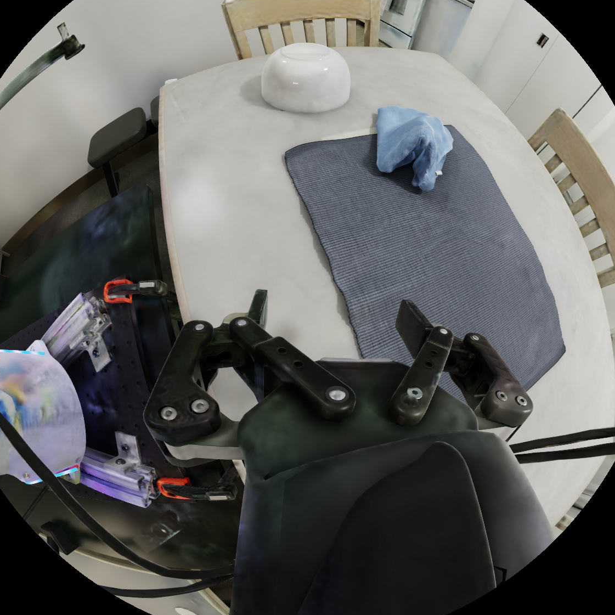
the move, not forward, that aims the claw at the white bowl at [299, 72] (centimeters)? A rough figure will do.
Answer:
2 left / 25 up
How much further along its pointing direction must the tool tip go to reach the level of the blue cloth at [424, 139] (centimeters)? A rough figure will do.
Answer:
12
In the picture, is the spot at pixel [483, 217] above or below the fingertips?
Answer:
above
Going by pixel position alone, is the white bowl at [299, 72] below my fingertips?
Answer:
no
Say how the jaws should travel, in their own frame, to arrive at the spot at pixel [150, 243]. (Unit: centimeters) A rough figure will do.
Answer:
23 left / 1 up / 14 forward
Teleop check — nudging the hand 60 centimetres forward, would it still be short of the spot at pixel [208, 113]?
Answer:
no
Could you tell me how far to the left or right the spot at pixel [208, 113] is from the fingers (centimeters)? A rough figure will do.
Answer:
17 left
